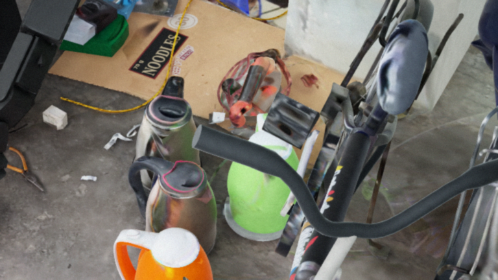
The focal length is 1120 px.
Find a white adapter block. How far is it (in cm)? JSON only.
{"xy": [58, 120], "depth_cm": 265.4}
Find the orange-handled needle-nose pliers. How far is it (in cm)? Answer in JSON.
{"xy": [26, 175], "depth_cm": 255.8}
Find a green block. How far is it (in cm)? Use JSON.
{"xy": [106, 42], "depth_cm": 282.2}
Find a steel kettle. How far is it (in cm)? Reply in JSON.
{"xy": [189, 201], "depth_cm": 231.0}
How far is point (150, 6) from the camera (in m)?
2.970
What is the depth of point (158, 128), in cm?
240.7
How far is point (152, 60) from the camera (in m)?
2.849
